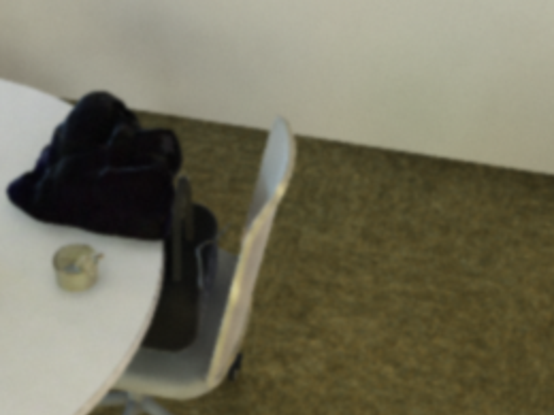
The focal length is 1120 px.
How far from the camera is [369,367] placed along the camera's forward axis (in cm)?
307.9

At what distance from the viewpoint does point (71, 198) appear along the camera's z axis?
2.346m

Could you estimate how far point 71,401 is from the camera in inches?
80.23

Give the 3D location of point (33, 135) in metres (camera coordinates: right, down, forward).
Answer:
(-0.583, -0.172, 2.629)

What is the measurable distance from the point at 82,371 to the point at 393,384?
1.171 meters

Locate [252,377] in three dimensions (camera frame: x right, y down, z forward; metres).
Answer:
(-0.069, 0.455, 3.034)

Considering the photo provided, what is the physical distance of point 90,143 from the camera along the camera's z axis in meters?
2.453

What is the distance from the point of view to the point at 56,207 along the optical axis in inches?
92.43

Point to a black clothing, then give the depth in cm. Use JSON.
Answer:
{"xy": [90, 186], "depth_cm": 234.7}

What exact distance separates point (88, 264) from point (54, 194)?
22.4 cm

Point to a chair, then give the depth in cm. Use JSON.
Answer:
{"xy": [233, 292], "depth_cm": 218.0}

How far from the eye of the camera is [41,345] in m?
2.134

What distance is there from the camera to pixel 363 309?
3.239 metres

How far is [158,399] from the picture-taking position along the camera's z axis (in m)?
2.966

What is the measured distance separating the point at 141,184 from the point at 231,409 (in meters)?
0.844
